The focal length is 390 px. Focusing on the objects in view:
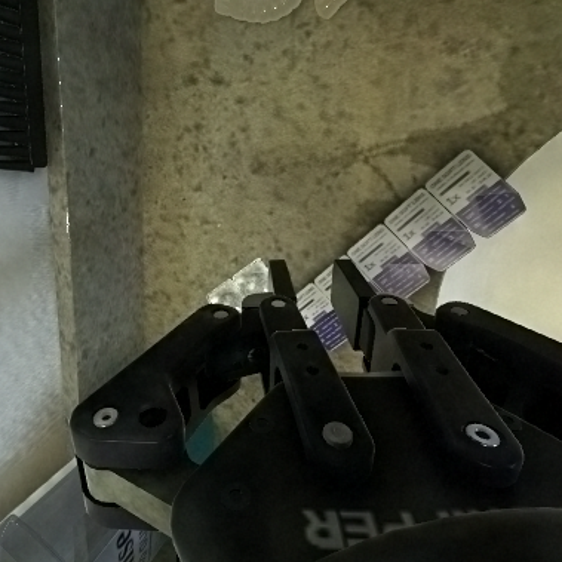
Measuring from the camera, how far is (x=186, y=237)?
0.306 m

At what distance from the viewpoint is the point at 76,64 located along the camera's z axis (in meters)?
0.221

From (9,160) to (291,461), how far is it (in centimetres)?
23.2

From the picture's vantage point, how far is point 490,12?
0.668 feet

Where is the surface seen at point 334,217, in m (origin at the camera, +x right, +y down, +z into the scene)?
(0.032, -0.043, 0.261)

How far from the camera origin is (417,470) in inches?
3.11

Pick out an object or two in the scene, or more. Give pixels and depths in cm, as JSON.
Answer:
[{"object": "blister strip", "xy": [381, 258], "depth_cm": 25.1}]

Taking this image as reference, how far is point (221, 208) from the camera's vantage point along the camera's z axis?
0.287 meters

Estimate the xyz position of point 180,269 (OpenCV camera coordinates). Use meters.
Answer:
(-0.087, -0.011, 0.317)

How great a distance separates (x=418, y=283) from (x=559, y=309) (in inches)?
7.24

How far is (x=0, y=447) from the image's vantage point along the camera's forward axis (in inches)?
10.01

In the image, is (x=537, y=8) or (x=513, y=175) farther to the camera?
(x=513, y=175)

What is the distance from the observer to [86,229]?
0.260 m

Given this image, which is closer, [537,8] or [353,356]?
[537,8]

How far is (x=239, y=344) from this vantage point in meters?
0.121

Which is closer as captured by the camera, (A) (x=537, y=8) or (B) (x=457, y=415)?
(B) (x=457, y=415)

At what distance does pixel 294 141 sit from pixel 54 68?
157 millimetres
